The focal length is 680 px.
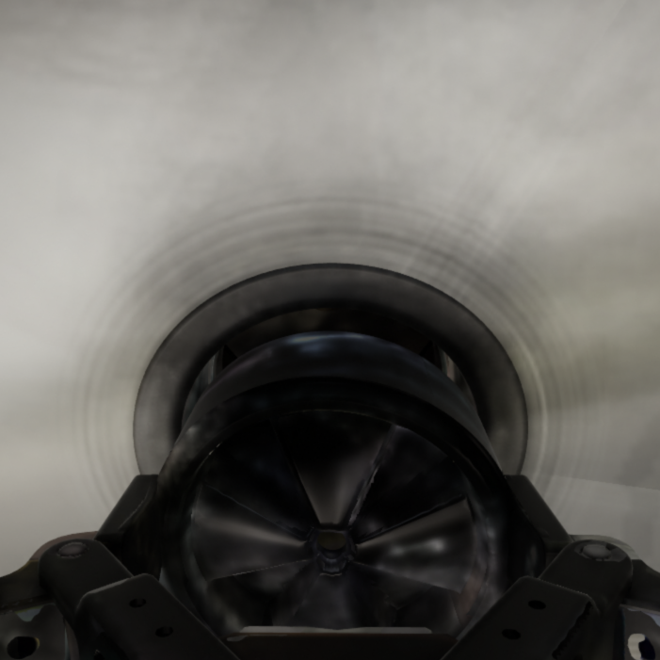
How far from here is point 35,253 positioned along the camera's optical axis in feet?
0.56

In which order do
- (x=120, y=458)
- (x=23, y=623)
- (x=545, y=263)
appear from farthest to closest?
(x=120, y=458) → (x=545, y=263) → (x=23, y=623)

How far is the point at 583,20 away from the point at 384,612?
0.15 metres

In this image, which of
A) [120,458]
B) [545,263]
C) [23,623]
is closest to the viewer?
[23,623]

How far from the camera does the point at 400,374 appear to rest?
160 mm

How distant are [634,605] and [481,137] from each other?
103 mm

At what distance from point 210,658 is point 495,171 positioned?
12.4 centimetres

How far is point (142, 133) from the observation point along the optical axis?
0.16m

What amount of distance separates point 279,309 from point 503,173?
66 mm

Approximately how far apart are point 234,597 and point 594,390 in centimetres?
11.2

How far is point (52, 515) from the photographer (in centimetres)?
20.7

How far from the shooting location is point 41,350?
0.18 metres

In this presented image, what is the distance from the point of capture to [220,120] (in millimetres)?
158

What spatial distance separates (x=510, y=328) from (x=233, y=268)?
7.5 cm

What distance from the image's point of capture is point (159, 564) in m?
0.16

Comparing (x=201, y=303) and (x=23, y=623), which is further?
(x=201, y=303)

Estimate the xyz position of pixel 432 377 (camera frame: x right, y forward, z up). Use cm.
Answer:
(2.5, 16.9, -1.2)

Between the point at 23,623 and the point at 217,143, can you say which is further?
the point at 217,143

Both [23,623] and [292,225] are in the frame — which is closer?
[23,623]

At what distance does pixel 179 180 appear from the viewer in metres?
0.16

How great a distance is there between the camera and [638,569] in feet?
0.43

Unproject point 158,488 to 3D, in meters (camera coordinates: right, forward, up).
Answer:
(-0.040, 0.161, -0.037)

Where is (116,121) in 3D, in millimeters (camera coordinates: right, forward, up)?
(-50, 158, 48)
